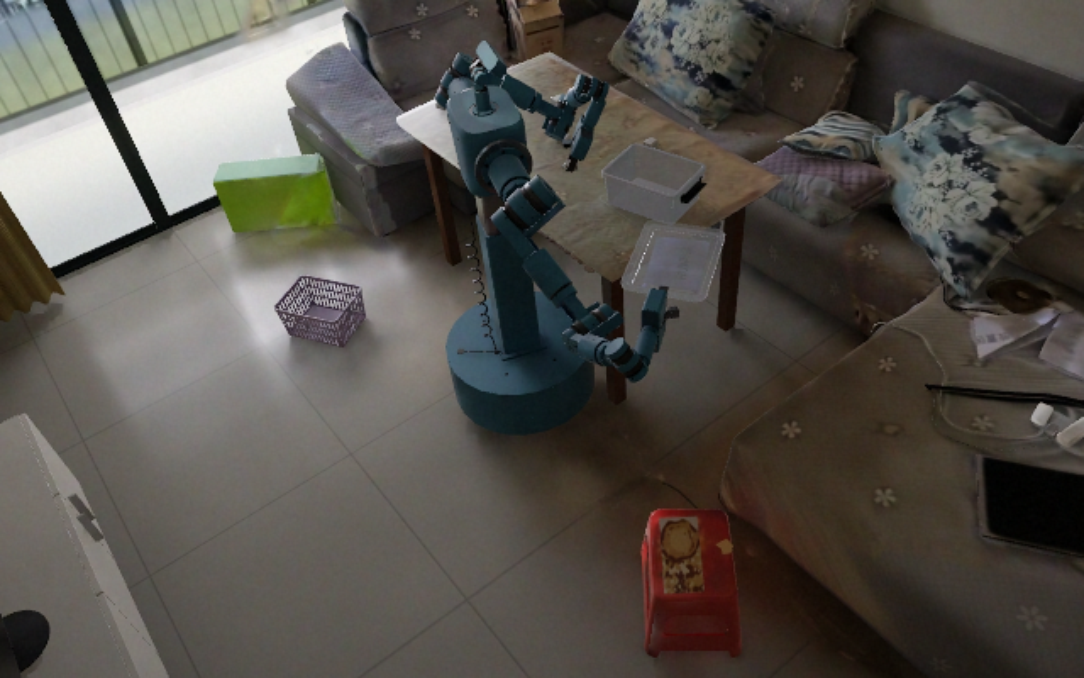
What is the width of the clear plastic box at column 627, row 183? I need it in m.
0.34
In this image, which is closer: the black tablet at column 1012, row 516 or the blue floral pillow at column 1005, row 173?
black tablet
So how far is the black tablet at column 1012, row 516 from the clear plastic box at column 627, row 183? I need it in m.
1.52
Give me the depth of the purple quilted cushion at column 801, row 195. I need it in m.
3.39
